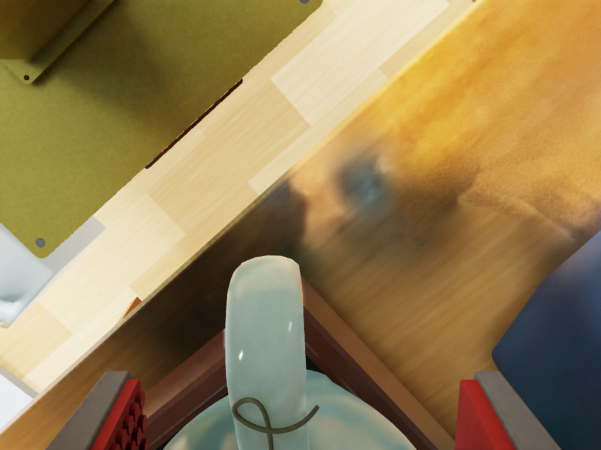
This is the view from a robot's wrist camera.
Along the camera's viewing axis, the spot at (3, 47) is 602 millimeters out.
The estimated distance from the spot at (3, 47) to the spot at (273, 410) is 594 millimeters.
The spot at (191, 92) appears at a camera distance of 720 millimeters.
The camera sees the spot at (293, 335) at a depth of 143 millimeters.
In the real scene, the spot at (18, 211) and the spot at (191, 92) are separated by 277 millimeters, point to point.
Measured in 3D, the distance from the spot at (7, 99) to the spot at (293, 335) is 707 millimeters.
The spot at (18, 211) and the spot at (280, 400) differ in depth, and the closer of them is the spot at (280, 400).
